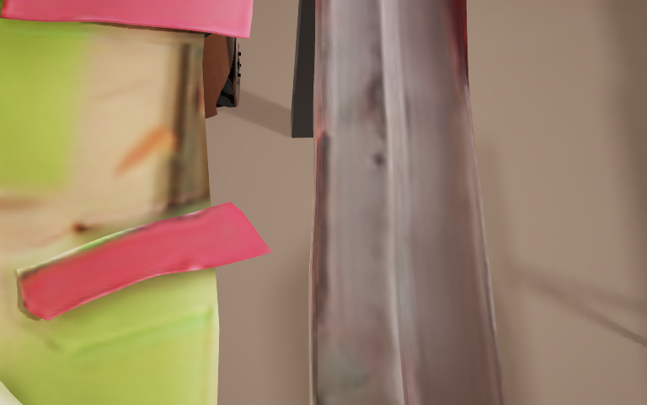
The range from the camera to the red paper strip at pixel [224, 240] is 23.3 cm.
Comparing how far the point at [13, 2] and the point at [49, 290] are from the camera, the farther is the point at [13, 2].
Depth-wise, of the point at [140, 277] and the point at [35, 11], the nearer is the point at [140, 277].
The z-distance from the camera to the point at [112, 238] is 23.3 cm.
